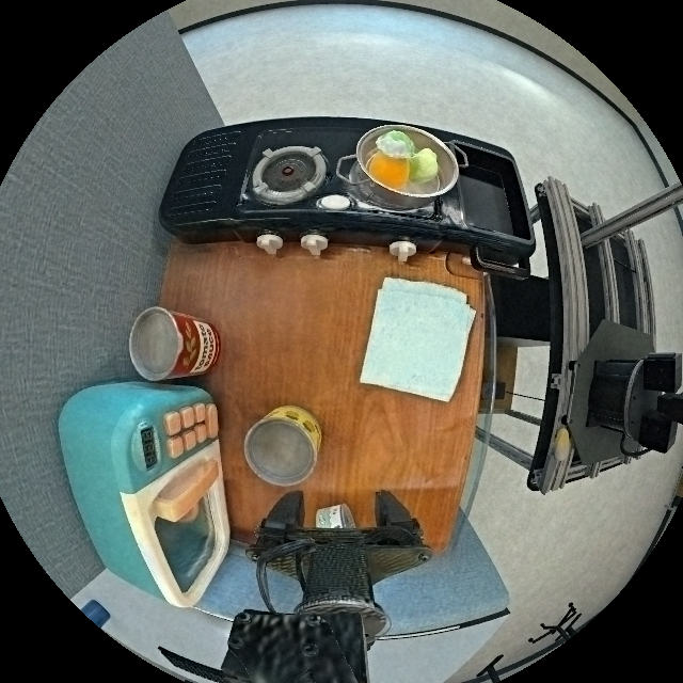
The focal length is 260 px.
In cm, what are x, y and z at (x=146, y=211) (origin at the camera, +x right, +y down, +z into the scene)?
(-23.6, -15.7, 22.3)

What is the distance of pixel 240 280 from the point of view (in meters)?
0.27

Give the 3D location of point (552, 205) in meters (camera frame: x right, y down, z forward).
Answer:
(0.316, -0.204, 0.257)

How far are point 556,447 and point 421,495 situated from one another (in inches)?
7.17

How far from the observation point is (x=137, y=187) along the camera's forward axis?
19.3 centimetres

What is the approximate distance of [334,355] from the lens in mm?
267

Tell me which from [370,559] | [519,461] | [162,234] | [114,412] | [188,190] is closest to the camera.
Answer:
[370,559]

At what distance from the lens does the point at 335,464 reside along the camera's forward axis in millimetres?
261

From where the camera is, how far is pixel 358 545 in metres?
0.10

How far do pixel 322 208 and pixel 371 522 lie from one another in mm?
354

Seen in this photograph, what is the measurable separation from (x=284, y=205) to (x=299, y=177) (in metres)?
0.04

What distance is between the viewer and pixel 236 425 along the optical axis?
0.26 m

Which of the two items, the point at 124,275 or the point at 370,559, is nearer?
the point at 370,559

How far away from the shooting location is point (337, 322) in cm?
26.9

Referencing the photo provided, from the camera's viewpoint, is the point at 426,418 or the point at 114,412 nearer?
the point at 114,412

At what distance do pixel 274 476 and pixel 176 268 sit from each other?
270 mm

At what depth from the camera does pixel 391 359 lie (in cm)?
26.2
